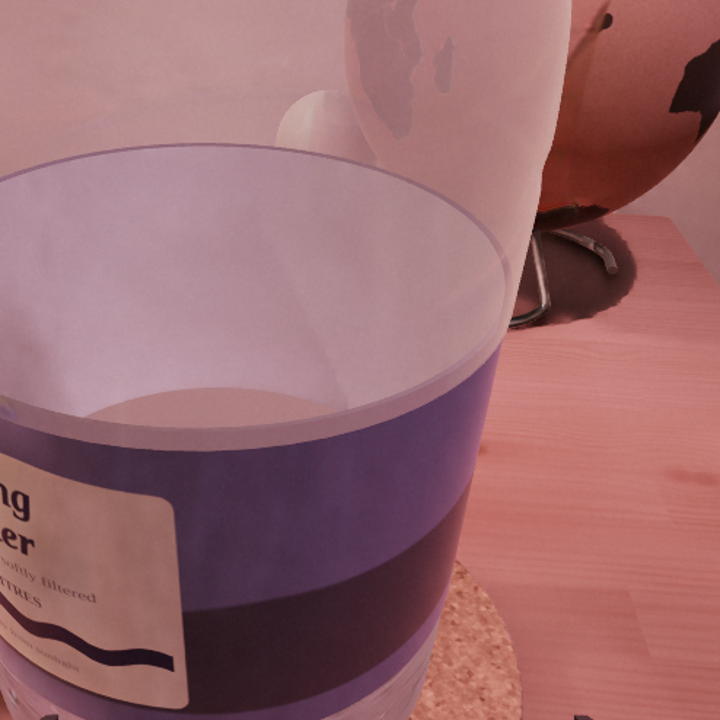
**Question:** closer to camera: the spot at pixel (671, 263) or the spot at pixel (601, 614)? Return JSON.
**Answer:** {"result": "spot at pixel (601, 614)"}

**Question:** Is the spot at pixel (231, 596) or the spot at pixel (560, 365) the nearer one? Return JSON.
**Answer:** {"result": "spot at pixel (231, 596)"}

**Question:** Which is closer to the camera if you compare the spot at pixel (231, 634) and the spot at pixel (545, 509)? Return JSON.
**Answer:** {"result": "spot at pixel (231, 634)"}

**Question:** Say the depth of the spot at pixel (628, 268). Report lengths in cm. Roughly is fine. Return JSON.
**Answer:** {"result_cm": 69}

